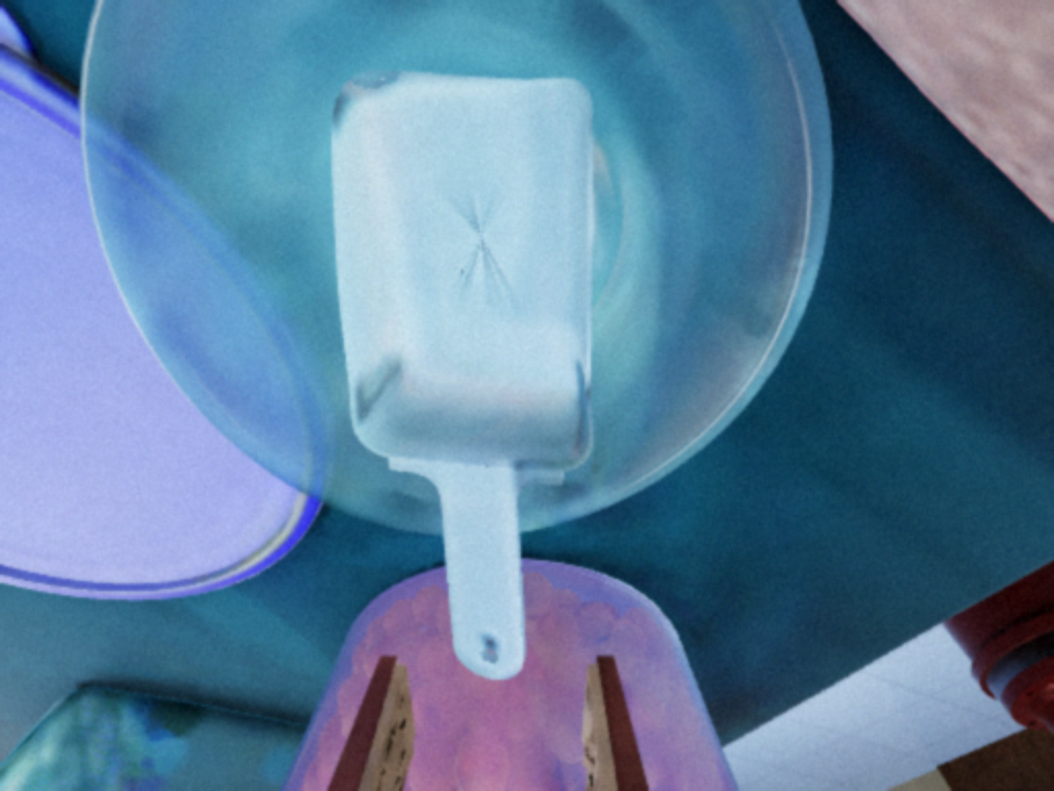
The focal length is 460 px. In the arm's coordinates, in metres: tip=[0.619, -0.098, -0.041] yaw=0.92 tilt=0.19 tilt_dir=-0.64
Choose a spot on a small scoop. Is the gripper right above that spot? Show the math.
Small scoop: at (482, 248)
Where the gripper would land: (502, 613)
Offset right in the image: about -0.004 m
Offset up in the image: about 0.079 m
Image right, in the arm's axes = (cos(yaw), sin(yaw)) = (cos(0.92), sin(0.92)) = (0.606, 0.796)
Image up, in the arm's axes = (-sin(yaw), cos(yaw)) = (-0.796, 0.606)
Move = offset right * image right + offset up * image up = -0.004 * (0.606, 0.796) + 0.079 * (-0.796, 0.606) = (-0.065, 0.045) m
Target = tip + move = (0.619, -0.098) + (-0.065, 0.045) = (0.554, -0.053) m
Distance to move = sqrt((-0.065)^2 + 0.045^2) = 0.079 m
Lined up (within 0.02 m)? 0.079 >= 0.02, so no
